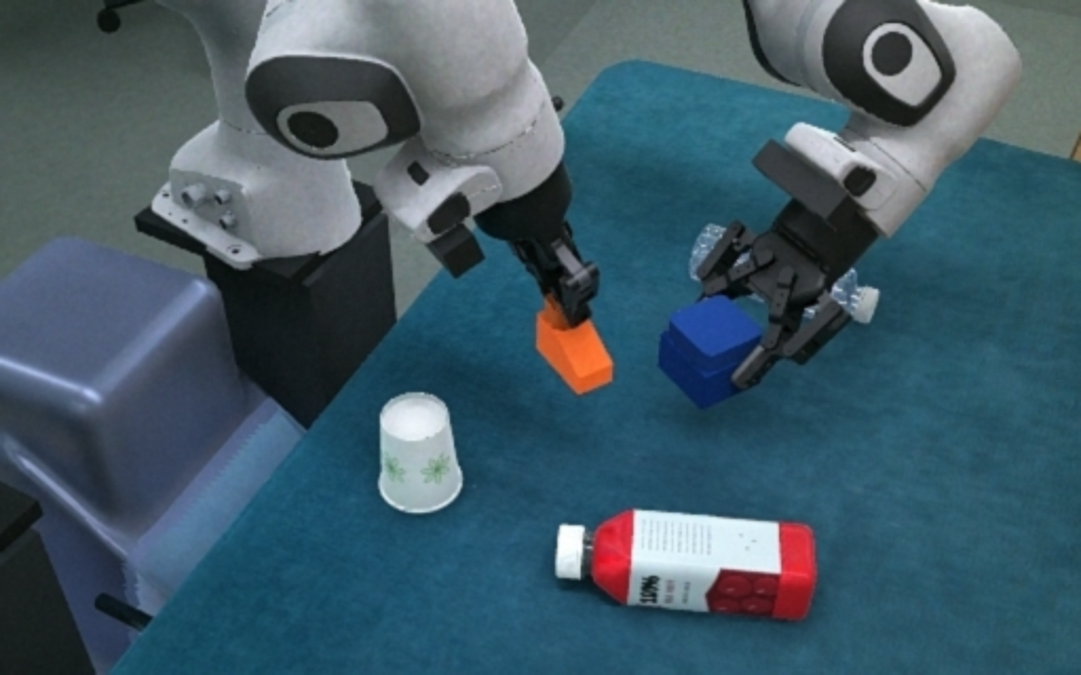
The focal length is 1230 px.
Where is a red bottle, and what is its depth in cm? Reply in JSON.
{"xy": [668, 547], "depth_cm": 92.1}
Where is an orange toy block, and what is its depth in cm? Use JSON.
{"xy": [590, 370], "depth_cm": 96.3}
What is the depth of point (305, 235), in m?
1.238
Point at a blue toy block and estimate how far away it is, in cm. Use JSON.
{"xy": [693, 346], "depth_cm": 99.9}
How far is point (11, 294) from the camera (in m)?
1.173
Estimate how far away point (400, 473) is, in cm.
99.2
